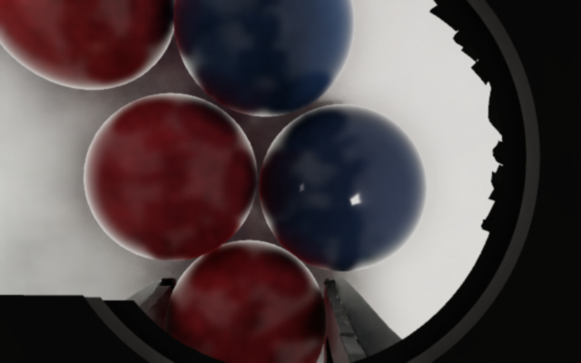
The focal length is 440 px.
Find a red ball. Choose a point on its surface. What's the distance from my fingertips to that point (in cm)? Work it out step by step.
Where the fingertips would meet: at (250, 300), depth: about 10.6 cm
Red ball: at (191, 180), depth: about 7.9 cm
Forward = object depth - fingertip depth = 7.9 - 10.6 = -2.7 cm
Right of the fingertips: about -0.8 cm
Down from the fingertips: about -2.9 cm
Distance = sqrt(forward^2 + right^2 + down^2) = sqrt((-2.7)^2 + (-0.8)^2 + (-2.9)^2) = 4.0 cm
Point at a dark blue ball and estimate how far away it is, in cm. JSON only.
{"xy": [347, 212], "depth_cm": 7.8}
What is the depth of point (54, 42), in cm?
7.5
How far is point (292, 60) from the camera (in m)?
0.075
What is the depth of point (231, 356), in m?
0.082
